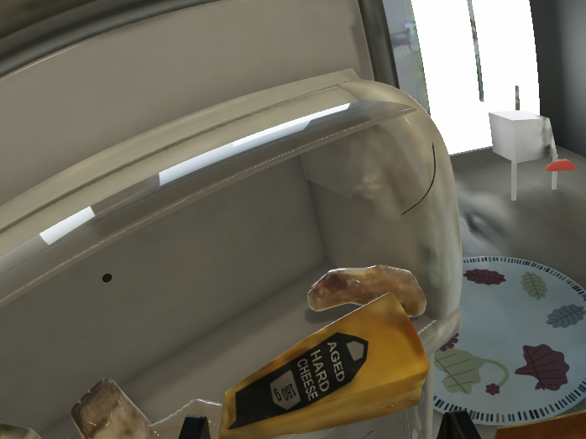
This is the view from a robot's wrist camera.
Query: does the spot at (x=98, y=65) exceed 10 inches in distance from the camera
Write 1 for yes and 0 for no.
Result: 0
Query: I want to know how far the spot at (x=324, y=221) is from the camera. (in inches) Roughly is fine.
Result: 12 inches
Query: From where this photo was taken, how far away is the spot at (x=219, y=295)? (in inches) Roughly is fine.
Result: 11 inches
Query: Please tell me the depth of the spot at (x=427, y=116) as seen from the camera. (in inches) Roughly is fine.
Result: 8 inches
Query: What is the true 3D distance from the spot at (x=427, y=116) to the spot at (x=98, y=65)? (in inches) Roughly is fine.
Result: 7 inches
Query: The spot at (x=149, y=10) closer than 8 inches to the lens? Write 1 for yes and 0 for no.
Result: 1
